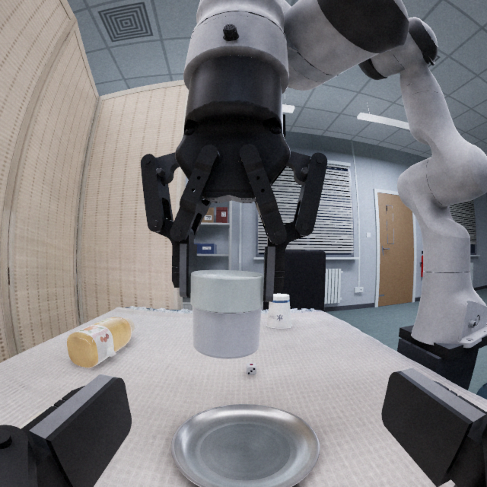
Before approaching the silver metal plate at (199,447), the arm must first move 4.7 cm left and 13.9 cm down.
Before approaching the spot at (230,97), the arm must first move 1.3 cm left and 14.7 cm up.
Before approaching the spot at (237,309), the arm must first move 0.9 cm left and 1.5 cm up.
